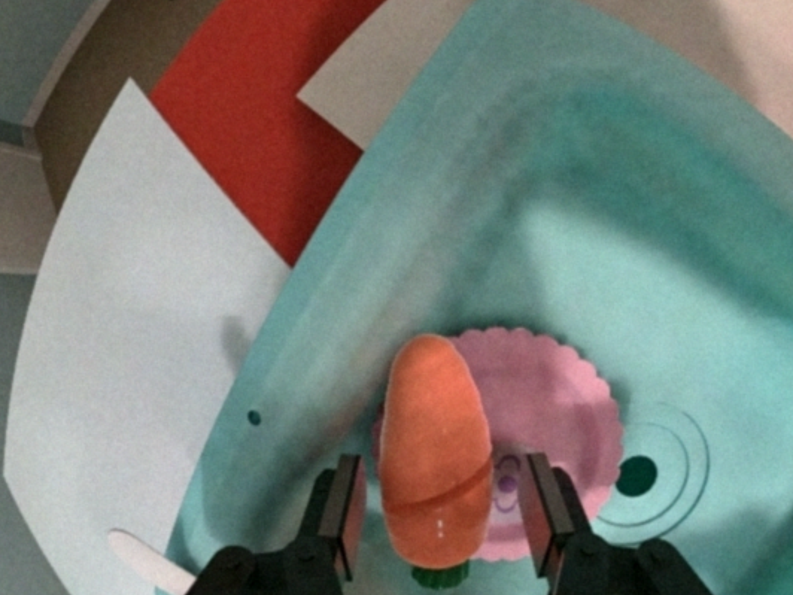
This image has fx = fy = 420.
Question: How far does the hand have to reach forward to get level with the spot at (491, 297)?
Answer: 3.6 centimeters ahead.

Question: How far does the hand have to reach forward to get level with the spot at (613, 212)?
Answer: 3.4 centimeters ahead.

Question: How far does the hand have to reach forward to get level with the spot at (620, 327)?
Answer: 2.3 centimeters ahead.

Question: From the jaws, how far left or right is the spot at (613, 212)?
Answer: For the spot at (613, 212): 6.0 centimeters to the right.

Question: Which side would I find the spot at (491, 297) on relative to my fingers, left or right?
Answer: The answer is right.

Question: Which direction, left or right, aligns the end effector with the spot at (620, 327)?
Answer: Looks like right.

